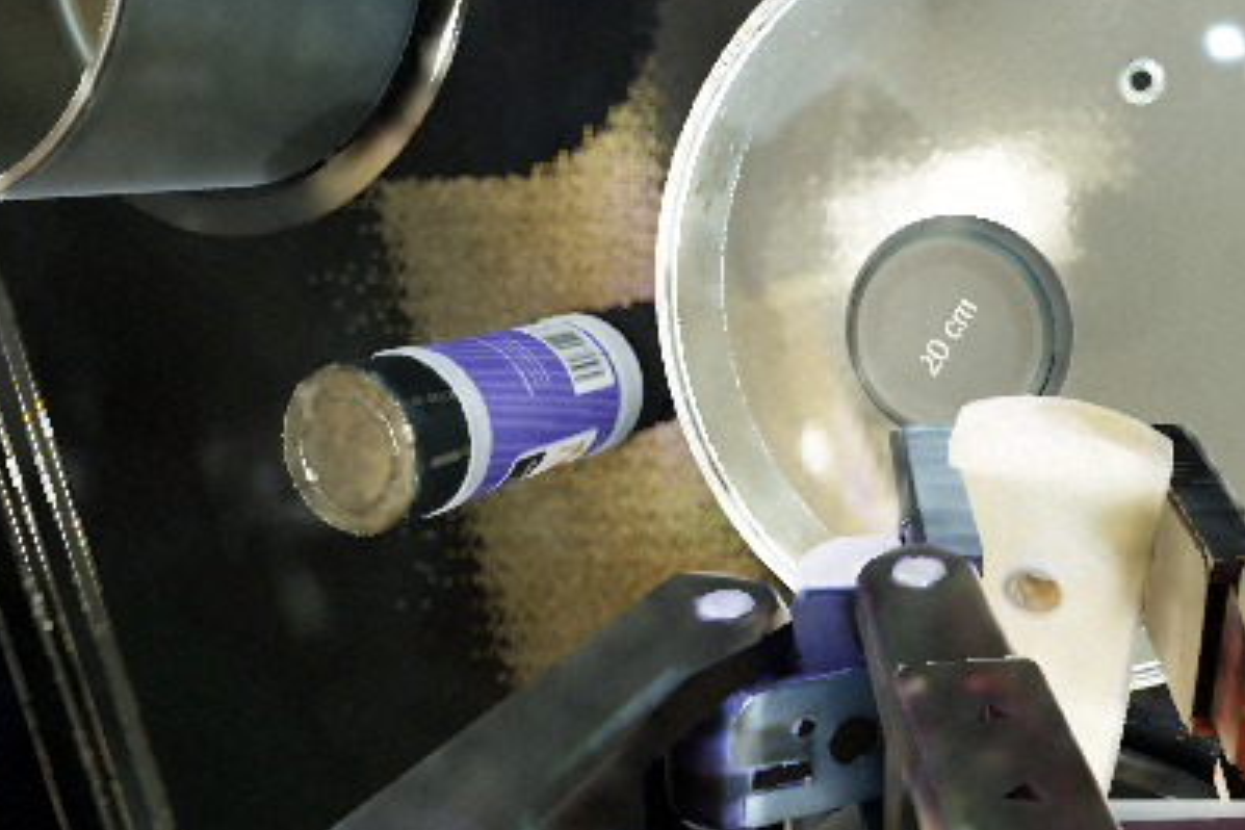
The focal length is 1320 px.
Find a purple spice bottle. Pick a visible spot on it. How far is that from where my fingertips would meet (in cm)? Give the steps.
Where the fingertips would meet: at (1033, 499), depth ≈ 17.1 cm
Purple spice bottle: at (585, 379), depth ≈ 39.1 cm
Forward = object depth − fingertip depth = 39.1 − 17.1 = 22.0 cm
Right of the fingertips ≈ -9.4 cm
Down from the fingertips ≈ -2.4 cm
Distance = √(forward² + right² + down²) = √(22.0² + (-9.4)² + (-2.4)²) = 24.0 cm
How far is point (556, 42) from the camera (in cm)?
40.9
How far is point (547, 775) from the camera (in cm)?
9.6
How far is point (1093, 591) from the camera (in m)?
0.156
